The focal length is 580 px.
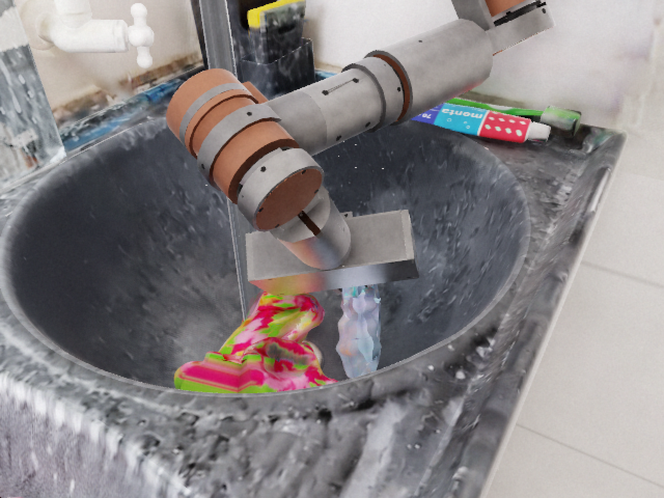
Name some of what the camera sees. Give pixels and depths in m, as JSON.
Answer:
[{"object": "white tap handle", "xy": [138, 37], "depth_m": 0.531}]

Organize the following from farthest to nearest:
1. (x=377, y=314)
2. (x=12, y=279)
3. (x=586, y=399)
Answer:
(x=586, y=399), (x=377, y=314), (x=12, y=279)

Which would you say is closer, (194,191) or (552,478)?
(194,191)

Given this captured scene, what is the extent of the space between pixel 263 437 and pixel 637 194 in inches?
19.93

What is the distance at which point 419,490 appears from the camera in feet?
0.991

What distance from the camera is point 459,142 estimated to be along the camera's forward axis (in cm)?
62.3

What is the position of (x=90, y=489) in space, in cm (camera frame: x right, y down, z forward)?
(-14.3, 14.3, 34.7)

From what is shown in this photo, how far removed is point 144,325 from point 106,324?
0.157ft

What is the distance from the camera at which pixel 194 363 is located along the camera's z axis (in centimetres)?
52.9

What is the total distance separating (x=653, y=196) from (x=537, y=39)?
8.15 inches

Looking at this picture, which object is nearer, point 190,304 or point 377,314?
point 377,314

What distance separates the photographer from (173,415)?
334 mm

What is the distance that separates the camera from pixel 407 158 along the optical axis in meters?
0.677

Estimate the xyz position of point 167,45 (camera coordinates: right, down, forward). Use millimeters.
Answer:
(-198, -245, 703)

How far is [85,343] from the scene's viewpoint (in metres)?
0.527

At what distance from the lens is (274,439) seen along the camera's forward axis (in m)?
0.322

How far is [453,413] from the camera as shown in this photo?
340mm

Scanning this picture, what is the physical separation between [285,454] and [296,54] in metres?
0.497
